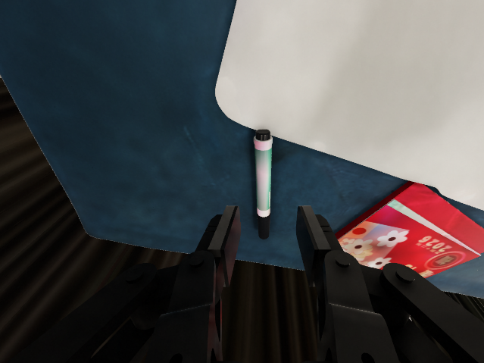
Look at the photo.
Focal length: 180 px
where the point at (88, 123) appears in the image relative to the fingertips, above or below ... above
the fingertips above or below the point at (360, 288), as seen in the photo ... above
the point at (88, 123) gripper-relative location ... 0.15 m to the left, 0.05 m up and 0.07 m forward
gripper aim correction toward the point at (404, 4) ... 0.08 m to the right and 0.11 m up
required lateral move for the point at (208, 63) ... left
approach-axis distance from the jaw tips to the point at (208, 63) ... 0.06 m
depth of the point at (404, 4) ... 0.10 m
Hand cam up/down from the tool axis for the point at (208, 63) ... up
